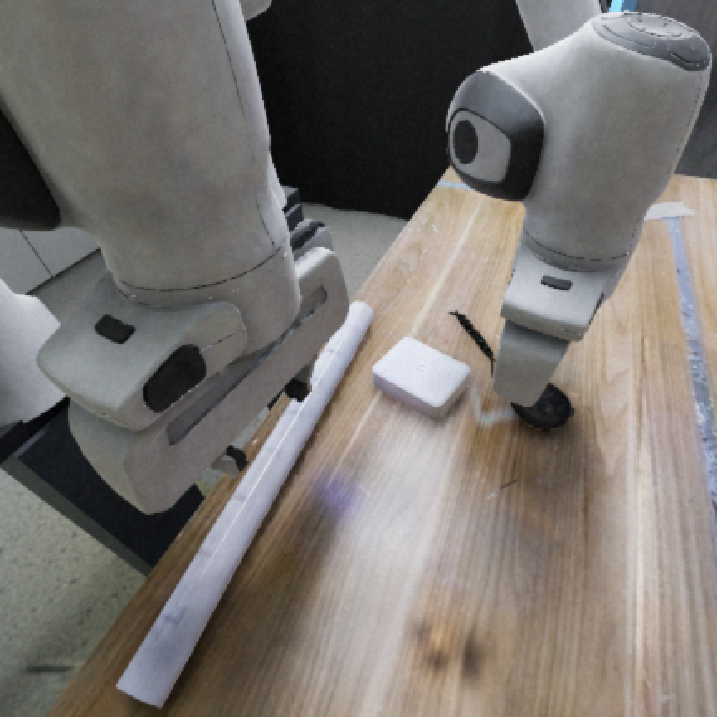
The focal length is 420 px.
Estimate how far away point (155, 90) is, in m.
0.13
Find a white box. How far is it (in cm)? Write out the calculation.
Position in the image: (422, 372)
Edges: (385, 355), (457, 397)
Span in pixels = √((457 − 385)² + (397 − 355)²) = 83 px
True span ≈ 10.1 cm
Depth = focal length × true span / span in pixels = 420 × 10.1 / 83 = 51.1 cm
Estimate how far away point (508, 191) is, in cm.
31.9
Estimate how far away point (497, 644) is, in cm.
33.0
